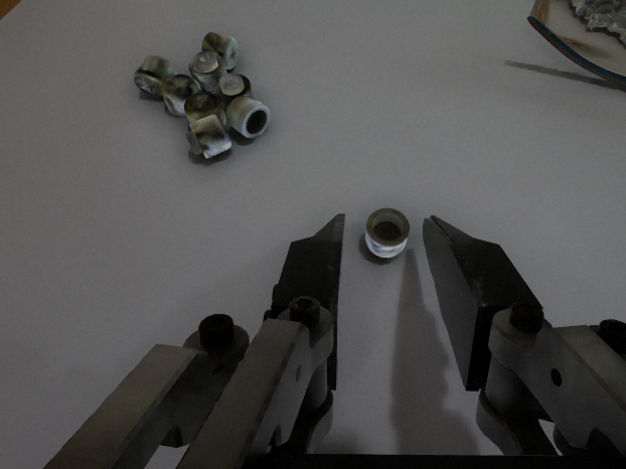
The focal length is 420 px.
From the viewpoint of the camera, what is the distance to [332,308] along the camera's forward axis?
0.079 metres

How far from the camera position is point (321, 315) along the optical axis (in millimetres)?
73

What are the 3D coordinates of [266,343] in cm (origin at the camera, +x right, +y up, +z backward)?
(-0.5, -1.4, -5.6)

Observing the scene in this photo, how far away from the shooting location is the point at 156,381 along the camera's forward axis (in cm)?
5.2

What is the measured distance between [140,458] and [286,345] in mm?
18

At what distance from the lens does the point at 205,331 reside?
0.066 m

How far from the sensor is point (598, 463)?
44 mm

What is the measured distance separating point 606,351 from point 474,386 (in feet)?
0.120

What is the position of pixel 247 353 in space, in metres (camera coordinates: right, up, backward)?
(-0.008, -0.014, -0.055)

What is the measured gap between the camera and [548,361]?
2.27 inches

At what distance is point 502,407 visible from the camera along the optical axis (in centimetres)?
7.2

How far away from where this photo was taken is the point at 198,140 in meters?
0.162

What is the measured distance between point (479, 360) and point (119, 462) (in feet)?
0.208
